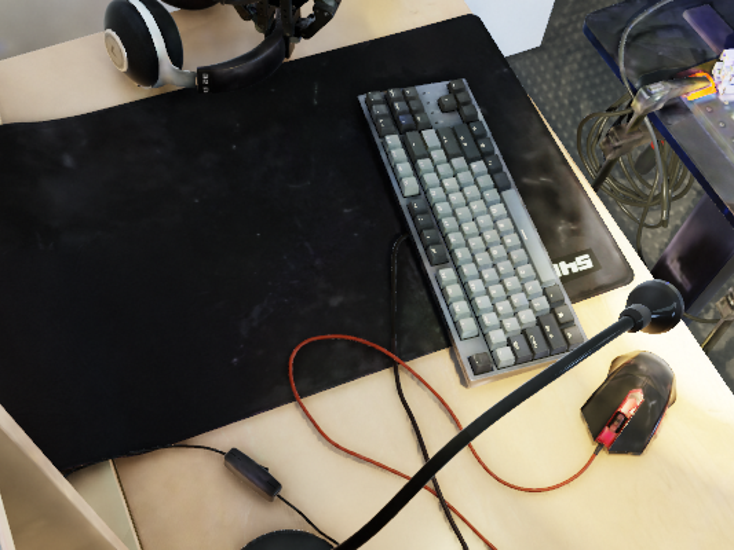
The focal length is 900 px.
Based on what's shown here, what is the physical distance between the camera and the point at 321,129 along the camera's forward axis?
1.02m

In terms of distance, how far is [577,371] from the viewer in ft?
2.96

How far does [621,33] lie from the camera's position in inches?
45.80

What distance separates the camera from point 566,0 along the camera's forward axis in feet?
7.23

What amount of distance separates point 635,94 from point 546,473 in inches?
20.55

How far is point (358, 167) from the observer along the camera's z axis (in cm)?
100.0

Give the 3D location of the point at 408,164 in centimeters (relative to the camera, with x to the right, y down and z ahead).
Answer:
(4.4, -11.8, 96.1)

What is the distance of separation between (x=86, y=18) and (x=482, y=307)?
0.94 meters

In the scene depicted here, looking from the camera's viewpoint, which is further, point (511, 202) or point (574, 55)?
point (574, 55)

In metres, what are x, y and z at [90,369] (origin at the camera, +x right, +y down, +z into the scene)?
(-0.262, 0.089, 0.853)

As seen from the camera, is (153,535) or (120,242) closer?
(153,535)

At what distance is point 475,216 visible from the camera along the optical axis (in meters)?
0.95

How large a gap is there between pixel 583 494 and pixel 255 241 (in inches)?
16.20

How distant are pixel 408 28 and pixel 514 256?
35.3 centimetres

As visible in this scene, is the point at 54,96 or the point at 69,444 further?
the point at 54,96

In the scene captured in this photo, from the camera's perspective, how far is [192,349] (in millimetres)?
883

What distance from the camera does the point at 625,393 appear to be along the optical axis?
0.85 metres
